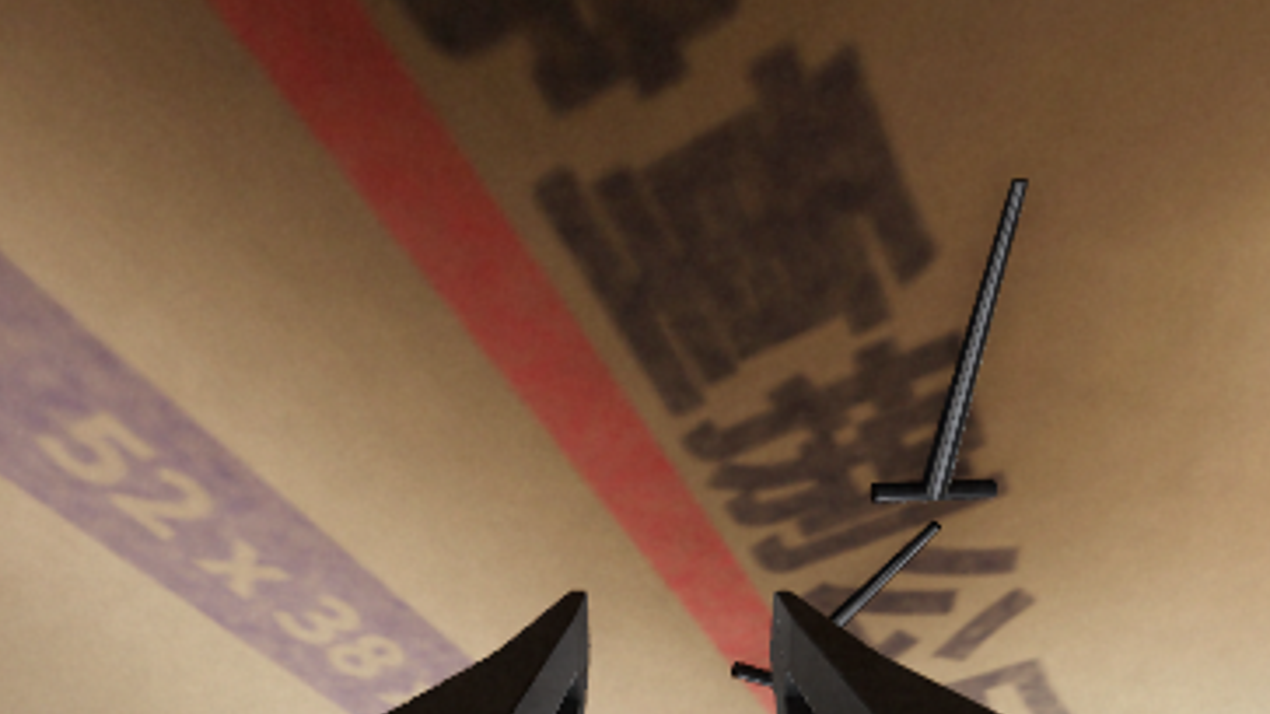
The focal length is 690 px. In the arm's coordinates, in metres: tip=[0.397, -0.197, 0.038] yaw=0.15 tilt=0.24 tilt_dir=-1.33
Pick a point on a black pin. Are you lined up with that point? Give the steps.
Black pin: pixel (974, 334)
Spot straight below the gripper: (672, 463)
Offset right in the image ≈ 0.059 m
Offset up in the image ≈ 0.035 m
Image right, in the arm's axes = (cos(yaw), sin(yaw)) = (cos(0.15), sin(0.15)) = (0.989, 0.149)
Image up, in the arm's axes = (-sin(yaw), cos(yaw)) = (-0.149, 0.989)
Move = offset right * image right + offset up * image up = 0.059 * (0.989, 0.149) + 0.035 * (-0.149, 0.989) = (0.053, 0.043) m
New position = tip + move = (0.397, -0.197) + (0.053, 0.043) = (0.450, -0.154) m
Distance to move = sqrt(0.053^2 + 0.043^2) = 0.068 m
Lined up (within 0.02 m)? 0.068 >= 0.02, so no
